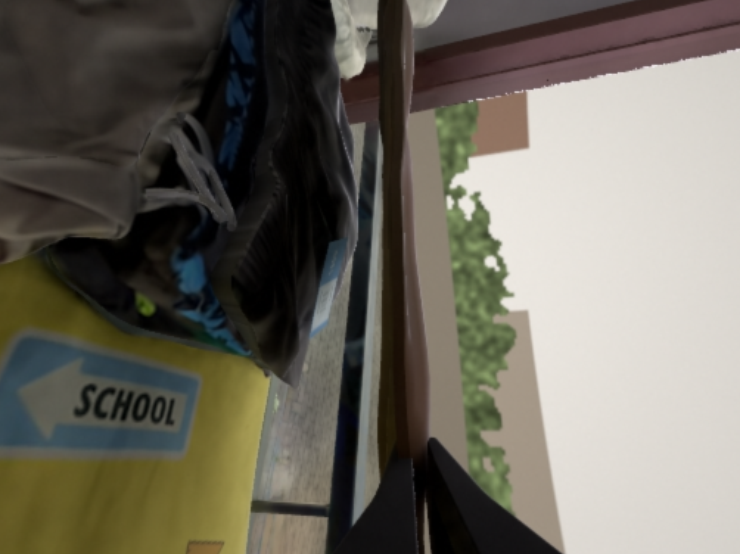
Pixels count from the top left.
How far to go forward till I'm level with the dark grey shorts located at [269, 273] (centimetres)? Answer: about 11.4 centimetres
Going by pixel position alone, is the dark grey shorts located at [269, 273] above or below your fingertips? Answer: above
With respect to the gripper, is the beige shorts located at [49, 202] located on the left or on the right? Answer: left
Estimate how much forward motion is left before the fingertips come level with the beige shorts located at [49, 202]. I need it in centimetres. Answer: about 7.7 centimetres
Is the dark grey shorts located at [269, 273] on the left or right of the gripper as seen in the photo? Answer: left
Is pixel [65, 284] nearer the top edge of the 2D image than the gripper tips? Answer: yes
